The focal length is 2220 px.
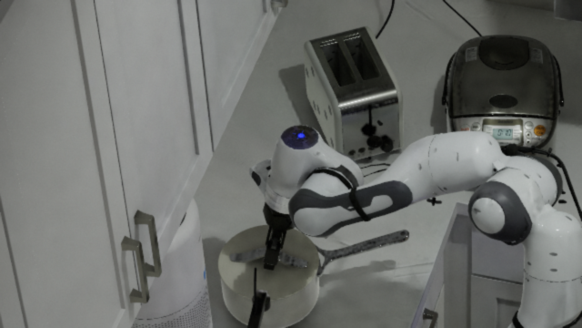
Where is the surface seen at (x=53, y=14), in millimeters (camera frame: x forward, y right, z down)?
(3197, -343, -216)

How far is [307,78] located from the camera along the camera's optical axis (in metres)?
4.840

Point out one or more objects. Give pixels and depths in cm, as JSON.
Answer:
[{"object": "cream saucepan", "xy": [299, 301], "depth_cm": 440.5}, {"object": "toaster", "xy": [336, 72], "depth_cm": 485.2}, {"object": "cabinet door", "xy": [164, 191], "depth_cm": 385.0}]

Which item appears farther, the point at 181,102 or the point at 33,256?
the point at 181,102

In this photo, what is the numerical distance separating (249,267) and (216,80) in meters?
0.553

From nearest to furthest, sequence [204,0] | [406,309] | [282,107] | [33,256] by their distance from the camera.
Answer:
[33,256] < [204,0] < [406,309] < [282,107]

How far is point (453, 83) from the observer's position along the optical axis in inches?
183.77

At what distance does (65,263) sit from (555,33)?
1.919 meters

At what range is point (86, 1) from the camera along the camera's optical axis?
3296 millimetres

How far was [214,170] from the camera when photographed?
4788 millimetres

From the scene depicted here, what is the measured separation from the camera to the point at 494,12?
510.0cm

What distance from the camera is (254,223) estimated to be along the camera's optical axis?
4671 millimetres

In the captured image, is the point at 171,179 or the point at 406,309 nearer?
the point at 171,179

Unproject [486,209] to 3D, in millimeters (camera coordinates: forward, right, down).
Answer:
(3896, 343, 79)

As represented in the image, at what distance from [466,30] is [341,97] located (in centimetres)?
53.2

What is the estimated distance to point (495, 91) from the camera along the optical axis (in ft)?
15.124

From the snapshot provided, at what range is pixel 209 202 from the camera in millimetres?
4722

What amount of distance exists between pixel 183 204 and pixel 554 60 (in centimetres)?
112.1
